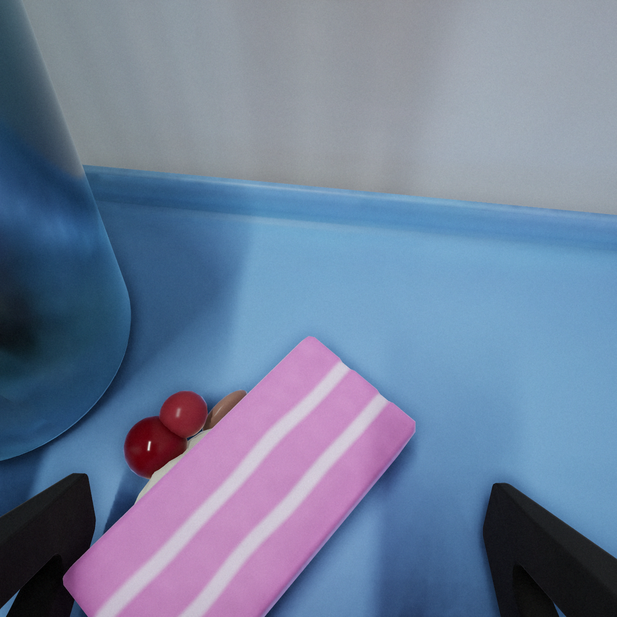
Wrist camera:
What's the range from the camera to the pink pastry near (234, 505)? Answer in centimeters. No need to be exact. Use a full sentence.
From where the picture was taken, the pink pastry near (234, 505) is about 10 cm away.

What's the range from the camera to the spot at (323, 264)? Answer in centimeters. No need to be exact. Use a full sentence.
From where the picture was taken, the spot at (323, 264) is about 15 cm away.

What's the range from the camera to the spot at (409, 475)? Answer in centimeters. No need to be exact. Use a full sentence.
From where the picture was taken, the spot at (409, 475) is about 12 cm away.

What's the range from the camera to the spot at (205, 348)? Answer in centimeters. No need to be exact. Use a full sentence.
From where the picture was taken, the spot at (205, 348) is about 14 cm away.

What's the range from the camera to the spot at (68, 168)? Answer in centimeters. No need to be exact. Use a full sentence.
From where the picture was taken, the spot at (68, 168) is about 9 cm away.

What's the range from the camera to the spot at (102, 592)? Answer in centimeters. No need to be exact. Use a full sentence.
From where the picture was taken, the spot at (102, 592) is about 9 cm away.

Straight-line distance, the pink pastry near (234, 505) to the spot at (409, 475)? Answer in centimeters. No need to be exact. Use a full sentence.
The distance from the pink pastry near (234, 505) to the spot at (409, 475) is 5 cm.

